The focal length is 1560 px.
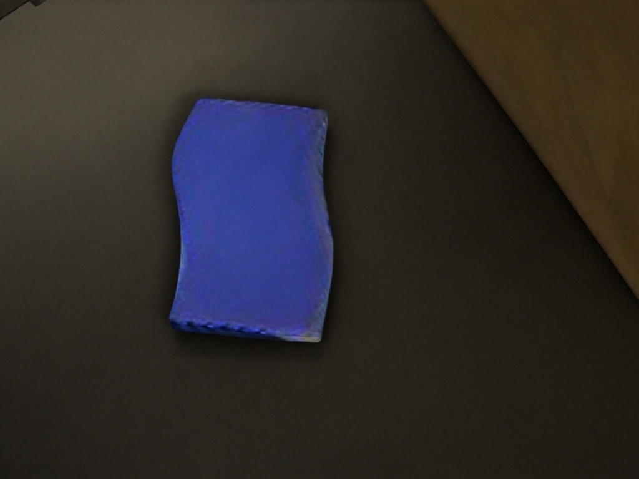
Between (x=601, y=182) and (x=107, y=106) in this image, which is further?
(x=107, y=106)

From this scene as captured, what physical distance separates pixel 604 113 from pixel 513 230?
11.0 cm

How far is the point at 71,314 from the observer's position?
29.19 inches

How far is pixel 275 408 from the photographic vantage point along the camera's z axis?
0.726m

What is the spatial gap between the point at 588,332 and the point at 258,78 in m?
0.206

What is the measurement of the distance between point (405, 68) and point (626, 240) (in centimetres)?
14.7

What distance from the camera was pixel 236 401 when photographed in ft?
2.387

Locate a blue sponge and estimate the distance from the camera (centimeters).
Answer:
(244, 198), 74.1 centimeters

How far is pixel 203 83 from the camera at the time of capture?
0.781m

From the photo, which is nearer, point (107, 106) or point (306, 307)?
point (306, 307)

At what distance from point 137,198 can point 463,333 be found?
0.171m

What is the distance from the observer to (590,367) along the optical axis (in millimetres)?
733

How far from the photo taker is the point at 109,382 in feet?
2.397

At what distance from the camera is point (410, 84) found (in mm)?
781

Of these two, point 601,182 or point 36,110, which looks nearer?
point 601,182

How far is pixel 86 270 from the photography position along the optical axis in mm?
749

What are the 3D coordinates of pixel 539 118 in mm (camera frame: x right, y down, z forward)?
(104, -57, 736)

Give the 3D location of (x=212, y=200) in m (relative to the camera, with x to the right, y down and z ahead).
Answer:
(-0.051, -0.018, 0.739)
